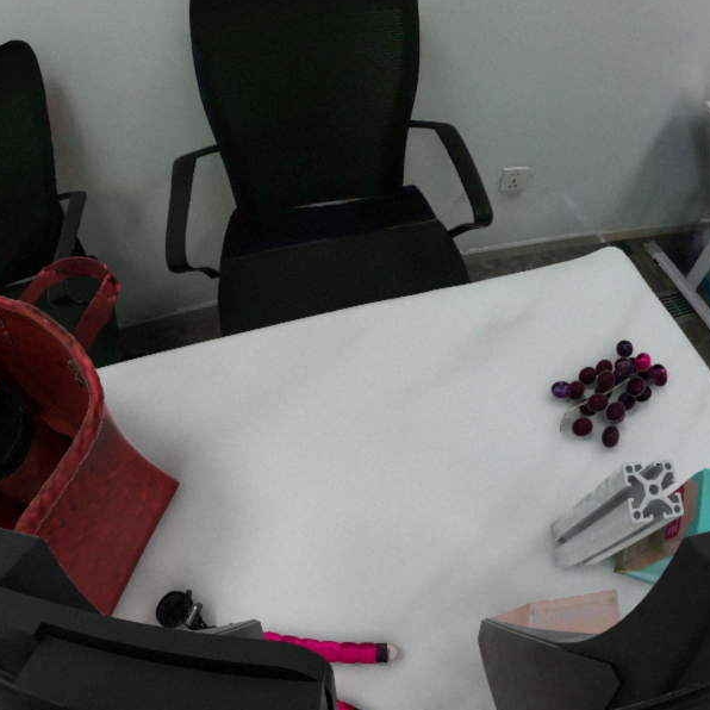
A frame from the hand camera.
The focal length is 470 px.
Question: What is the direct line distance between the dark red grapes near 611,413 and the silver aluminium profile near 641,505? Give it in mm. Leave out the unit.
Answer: 163

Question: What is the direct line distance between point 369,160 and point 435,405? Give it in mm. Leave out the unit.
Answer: 712

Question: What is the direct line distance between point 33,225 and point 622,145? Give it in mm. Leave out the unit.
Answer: 1676

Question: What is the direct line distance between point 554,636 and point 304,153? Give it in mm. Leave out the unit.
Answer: 961

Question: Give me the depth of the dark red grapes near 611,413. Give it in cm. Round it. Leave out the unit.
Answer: 37

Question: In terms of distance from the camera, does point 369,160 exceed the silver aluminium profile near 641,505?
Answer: yes

